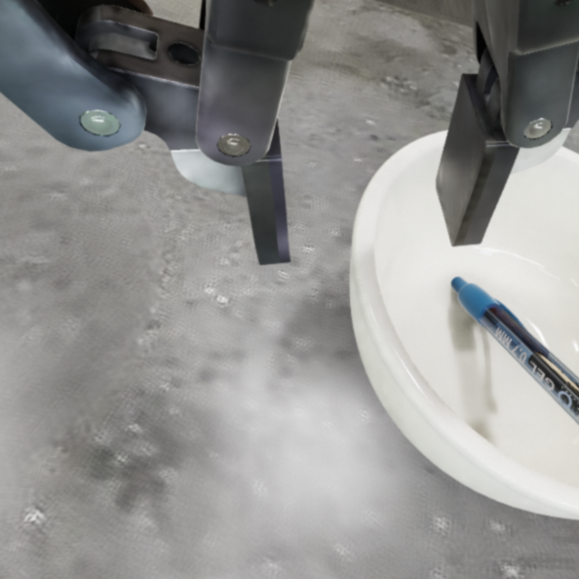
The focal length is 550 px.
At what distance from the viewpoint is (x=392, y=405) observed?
143 mm

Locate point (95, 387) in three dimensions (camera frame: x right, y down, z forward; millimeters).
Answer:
(-54, 27, 182)

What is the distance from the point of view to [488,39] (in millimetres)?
89

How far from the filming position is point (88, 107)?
0.084 metres

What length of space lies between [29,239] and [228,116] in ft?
0.455

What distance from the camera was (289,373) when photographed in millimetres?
193

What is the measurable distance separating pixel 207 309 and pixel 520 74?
0.463ft

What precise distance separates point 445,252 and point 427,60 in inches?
6.11

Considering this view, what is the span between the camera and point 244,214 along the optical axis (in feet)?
0.736

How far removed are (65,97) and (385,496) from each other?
5.68 inches

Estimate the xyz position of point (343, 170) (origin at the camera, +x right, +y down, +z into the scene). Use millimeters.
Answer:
(26, -55, 247)

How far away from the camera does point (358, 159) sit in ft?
0.829

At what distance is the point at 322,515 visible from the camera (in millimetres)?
171

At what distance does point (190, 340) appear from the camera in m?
0.194

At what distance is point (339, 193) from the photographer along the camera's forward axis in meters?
0.239

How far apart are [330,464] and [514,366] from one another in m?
0.078

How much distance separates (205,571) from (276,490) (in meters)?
0.026

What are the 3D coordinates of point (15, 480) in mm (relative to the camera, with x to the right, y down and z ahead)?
(-68, 48, 167)
